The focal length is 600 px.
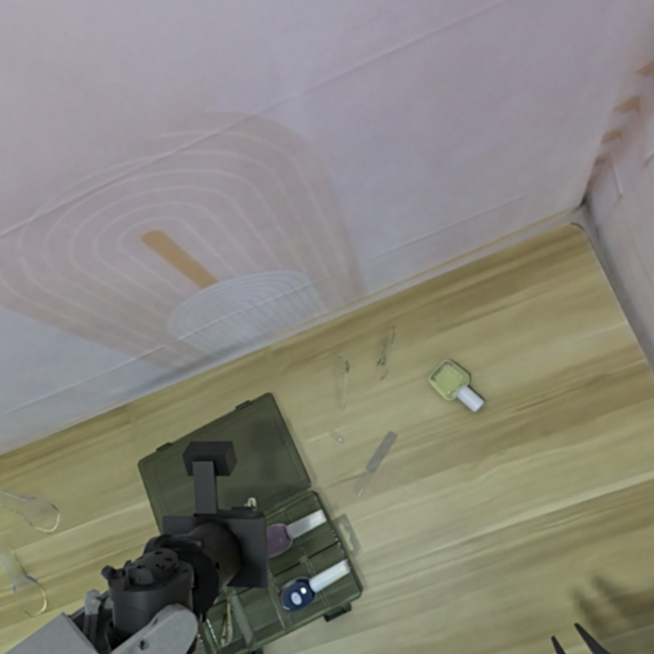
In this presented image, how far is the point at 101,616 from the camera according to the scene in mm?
440

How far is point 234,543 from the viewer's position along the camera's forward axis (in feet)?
1.744

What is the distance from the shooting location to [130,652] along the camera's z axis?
0.377 metres

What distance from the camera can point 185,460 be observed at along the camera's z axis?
21.36 inches

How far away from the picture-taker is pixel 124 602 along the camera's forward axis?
1.317ft

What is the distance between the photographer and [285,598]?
2.174 feet

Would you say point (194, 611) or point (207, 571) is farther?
point (207, 571)

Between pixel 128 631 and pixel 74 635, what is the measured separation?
0.036 m

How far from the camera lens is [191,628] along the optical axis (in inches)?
15.73

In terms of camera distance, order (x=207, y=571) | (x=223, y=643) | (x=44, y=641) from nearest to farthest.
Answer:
(x=44, y=641), (x=207, y=571), (x=223, y=643)

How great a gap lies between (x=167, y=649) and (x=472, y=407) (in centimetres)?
41.8

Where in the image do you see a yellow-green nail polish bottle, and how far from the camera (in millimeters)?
(448, 377), 686 millimeters

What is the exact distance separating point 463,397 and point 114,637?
434mm

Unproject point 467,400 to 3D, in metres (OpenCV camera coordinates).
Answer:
(0.160, 0.091, 0.680)

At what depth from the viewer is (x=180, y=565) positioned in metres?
0.446

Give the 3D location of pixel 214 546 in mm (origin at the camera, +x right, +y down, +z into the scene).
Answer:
(-98, 194, 502)

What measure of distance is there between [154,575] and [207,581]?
0.076m

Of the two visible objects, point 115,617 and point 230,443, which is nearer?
point 115,617

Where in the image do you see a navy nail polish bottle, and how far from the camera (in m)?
(299,593), 0.661 m
